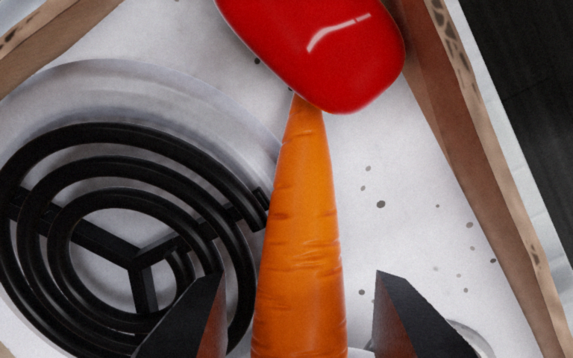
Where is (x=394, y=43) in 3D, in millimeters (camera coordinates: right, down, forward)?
(26, -33, 99)

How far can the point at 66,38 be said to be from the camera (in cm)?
11.8

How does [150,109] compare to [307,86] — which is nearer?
[307,86]

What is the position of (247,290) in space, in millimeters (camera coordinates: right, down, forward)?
(-13, 38, 138)

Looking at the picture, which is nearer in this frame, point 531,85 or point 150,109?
point 150,109

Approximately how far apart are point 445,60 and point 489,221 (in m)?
0.057

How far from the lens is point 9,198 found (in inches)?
5.38

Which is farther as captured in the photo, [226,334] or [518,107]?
[518,107]

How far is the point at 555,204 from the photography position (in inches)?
28.12

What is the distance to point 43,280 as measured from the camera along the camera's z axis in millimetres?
148

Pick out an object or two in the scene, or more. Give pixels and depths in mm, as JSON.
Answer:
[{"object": "carrot", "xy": [288, 279], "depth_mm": 113}]

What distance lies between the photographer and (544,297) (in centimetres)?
10.2

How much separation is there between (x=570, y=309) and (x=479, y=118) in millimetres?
221

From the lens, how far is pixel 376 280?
119mm

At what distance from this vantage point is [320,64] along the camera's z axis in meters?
0.099

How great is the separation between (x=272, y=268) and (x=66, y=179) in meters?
0.071

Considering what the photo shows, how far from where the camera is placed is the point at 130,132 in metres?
0.121

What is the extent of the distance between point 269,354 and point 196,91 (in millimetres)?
80
